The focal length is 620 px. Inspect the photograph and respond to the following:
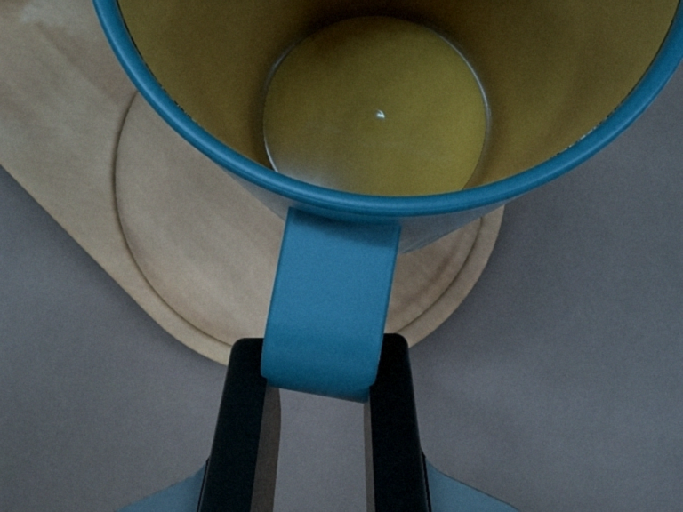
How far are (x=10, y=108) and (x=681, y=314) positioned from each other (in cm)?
23.1

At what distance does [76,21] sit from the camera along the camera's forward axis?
0.668ft

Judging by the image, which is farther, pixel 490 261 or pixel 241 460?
pixel 490 261

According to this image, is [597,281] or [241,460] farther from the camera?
[597,281]

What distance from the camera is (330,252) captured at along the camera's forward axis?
0.09 meters

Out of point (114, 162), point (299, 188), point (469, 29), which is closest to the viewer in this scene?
point (299, 188)

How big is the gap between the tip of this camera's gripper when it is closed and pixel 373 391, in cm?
1.9

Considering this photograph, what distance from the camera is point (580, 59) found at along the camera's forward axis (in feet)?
0.36

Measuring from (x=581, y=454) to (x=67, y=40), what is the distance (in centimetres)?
21.6

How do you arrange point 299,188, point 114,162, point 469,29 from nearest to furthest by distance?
point 299,188, point 469,29, point 114,162

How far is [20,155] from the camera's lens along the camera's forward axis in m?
0.20

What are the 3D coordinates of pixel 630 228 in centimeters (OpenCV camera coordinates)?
(9.8, -0.9, 21.0)

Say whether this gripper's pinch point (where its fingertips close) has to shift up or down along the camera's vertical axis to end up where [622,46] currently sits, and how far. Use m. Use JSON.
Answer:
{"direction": "up", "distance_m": 0.051}

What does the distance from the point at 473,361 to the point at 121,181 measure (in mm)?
128

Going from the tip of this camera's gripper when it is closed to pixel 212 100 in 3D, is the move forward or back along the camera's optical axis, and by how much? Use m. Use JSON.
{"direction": "forward", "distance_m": 0.019}

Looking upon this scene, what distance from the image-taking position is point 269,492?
90 mm

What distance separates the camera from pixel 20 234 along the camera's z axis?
0.686 feet

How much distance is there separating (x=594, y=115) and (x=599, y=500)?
159 mm

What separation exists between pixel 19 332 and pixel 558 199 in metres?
0.19

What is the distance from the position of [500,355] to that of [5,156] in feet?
0.57

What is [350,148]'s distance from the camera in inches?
6.29

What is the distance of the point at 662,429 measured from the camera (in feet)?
0.66

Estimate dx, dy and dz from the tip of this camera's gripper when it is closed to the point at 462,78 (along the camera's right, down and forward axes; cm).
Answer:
(3.5, -6.7, 6.0)

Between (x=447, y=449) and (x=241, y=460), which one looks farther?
(x=447, y=449)

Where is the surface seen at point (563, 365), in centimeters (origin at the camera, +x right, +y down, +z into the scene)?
(7.3, 3.6, 20.3)

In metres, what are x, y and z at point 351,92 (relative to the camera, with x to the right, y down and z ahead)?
(0.003, -0.043, 0.162)

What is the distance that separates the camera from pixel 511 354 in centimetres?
20.4
